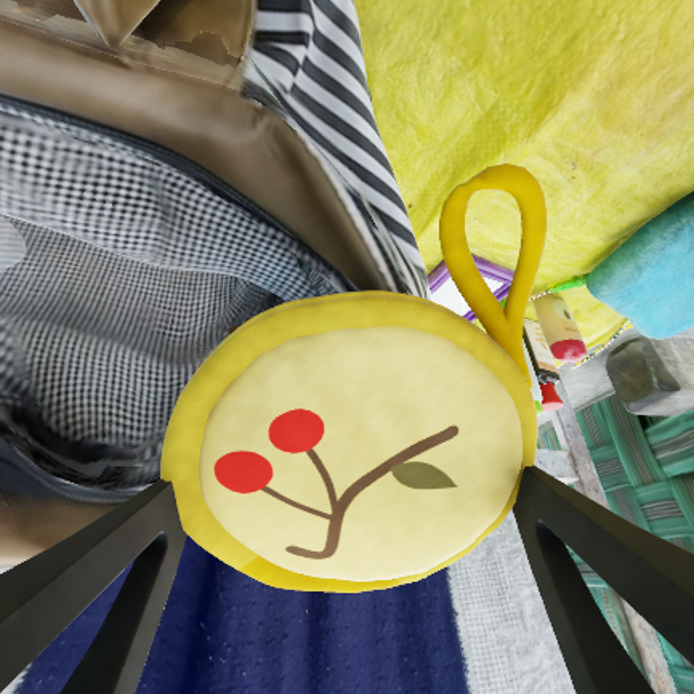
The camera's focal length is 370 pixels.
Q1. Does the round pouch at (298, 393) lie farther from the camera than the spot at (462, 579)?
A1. No

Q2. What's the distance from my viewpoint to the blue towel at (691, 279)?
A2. 31.1 centimetres

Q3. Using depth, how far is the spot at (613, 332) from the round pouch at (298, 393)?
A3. 50.6 centimetres

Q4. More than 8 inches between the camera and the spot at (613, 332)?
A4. Yes

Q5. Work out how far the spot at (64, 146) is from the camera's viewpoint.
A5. 9.6 centimetres

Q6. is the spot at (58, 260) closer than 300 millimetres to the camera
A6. Yes

